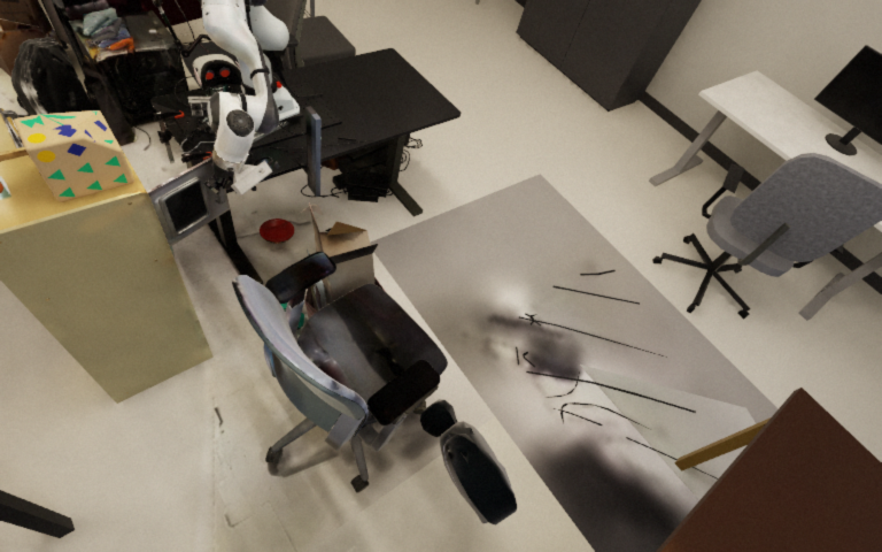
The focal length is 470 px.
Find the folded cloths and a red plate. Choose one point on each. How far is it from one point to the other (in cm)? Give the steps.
Folded cloths: at (111, 43), depth ≈ 239.1 cm
Red plate: at (284, 228), depth ≈ 254.2 cm
Gap across the image ≈ 123.6 cm
Depth gap = 254.2 - 239.1 = 15.1 cm
Total distance = √(gap across the image² + depth gap²) = √(123.6² + 15.1²) = 124.5 cm
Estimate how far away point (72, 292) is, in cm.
136.3
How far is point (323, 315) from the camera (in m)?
1.749
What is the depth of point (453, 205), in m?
2.942
